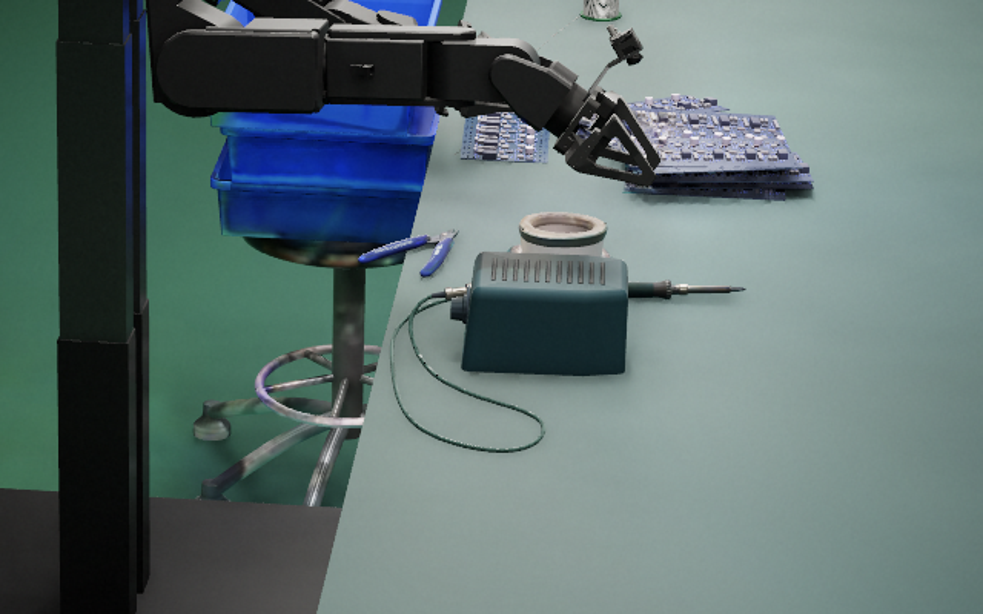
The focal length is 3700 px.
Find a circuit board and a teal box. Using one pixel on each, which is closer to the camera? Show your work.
Circuit board: at (733, 151), depth: about 429.4 cm
Teal box: at (536, 312), depth: about 371.2 cm
Depths: 371.2 < 429.4
Closer: teal box
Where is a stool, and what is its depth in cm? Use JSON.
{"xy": [349, 369], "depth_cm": 506.5}
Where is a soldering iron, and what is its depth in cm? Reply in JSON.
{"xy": [662, 292], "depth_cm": 393.9}
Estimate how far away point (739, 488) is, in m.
3.482
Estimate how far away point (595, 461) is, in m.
3.533
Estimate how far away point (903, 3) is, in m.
5.054
